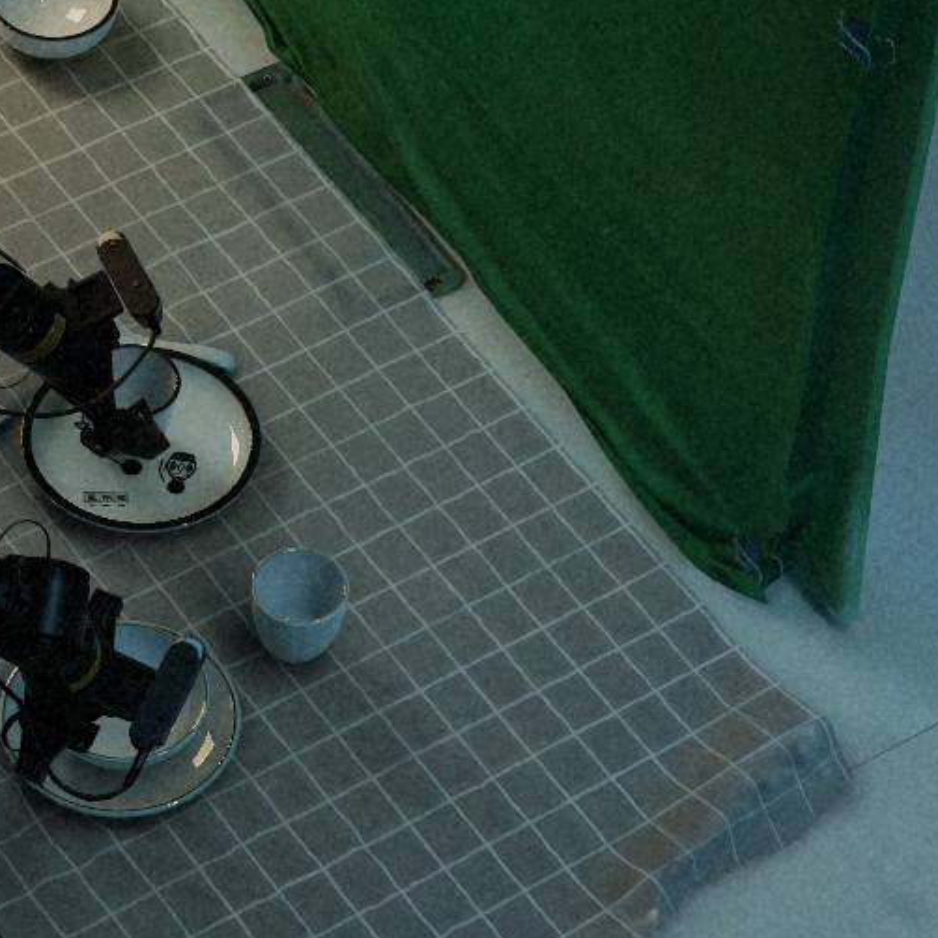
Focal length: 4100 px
camera depth of the cup seen at (288, 587): 3.15 meters
the cup seen at (288, 587)_width: 0.07 meters
